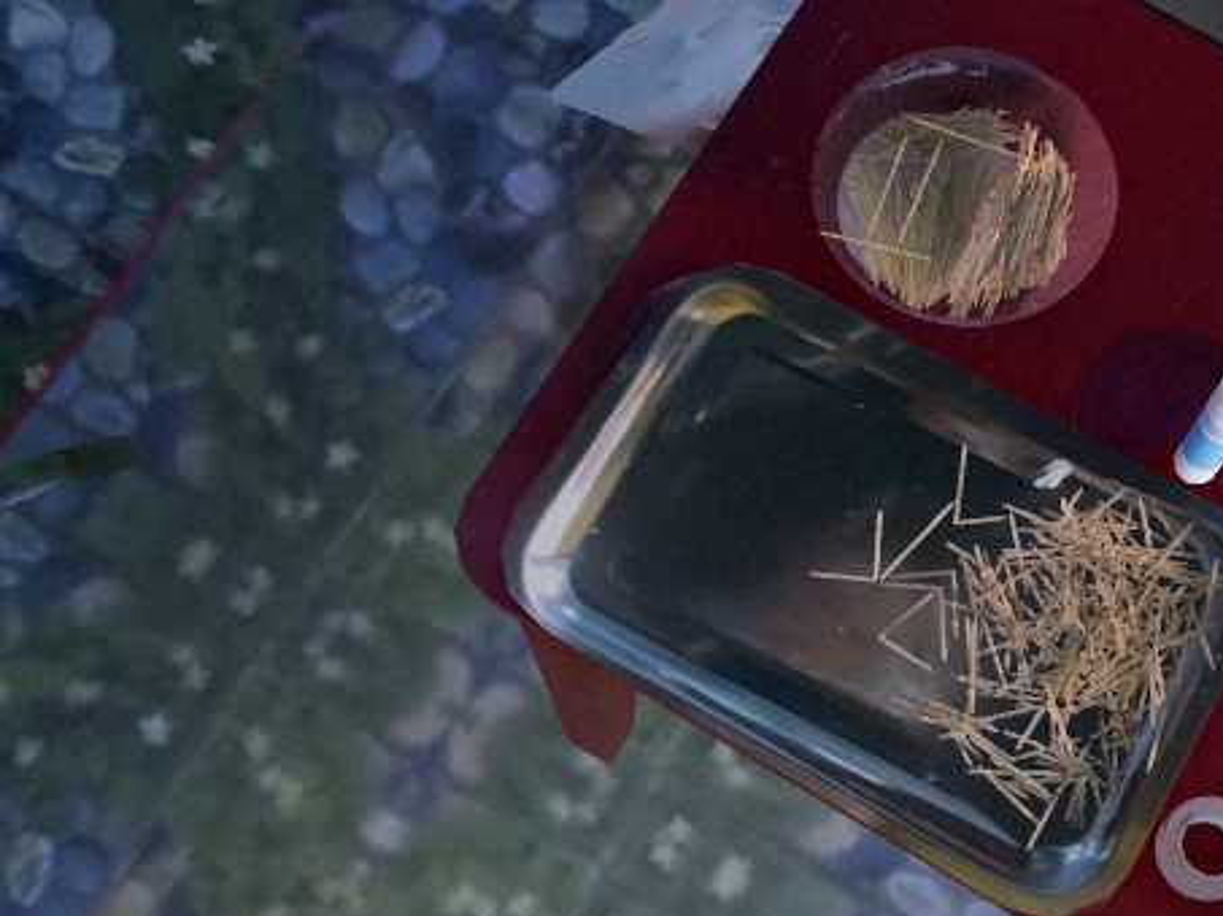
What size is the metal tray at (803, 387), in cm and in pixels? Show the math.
Real span ≈ 32.2 cm
Opposite edges: (593, 396), (1190, 754)
Apparent span = √((1190 - 593)² + (754 - 396)²) = 696 px
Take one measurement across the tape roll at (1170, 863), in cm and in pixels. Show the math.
Real span ≈ 4.5 cm
Opposite edges: (1208, 797), (1208, 899)
Apparent span = 899 - 797 = 102 px
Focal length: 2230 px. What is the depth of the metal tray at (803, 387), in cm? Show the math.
Depth = focal length · real span / apparent span = 2230 · 32.2 / 696 = 103.2 cm
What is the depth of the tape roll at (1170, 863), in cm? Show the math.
Depth = focal length · real span / apparent span = 2230 · 4.5 / 102 = 98.4 cm
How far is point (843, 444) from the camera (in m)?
1.065
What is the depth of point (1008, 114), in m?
1.113
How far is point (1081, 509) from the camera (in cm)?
105.5
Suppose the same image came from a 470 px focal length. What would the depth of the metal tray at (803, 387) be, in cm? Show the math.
Depth = focal length · real span / apparent span = 470 · 32.2 / 696 = 21.7 cm
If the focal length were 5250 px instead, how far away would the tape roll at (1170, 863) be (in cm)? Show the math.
Depth = focal length · real span / apparent span = 5250 · 4.5 / 102 = 231.6 cm
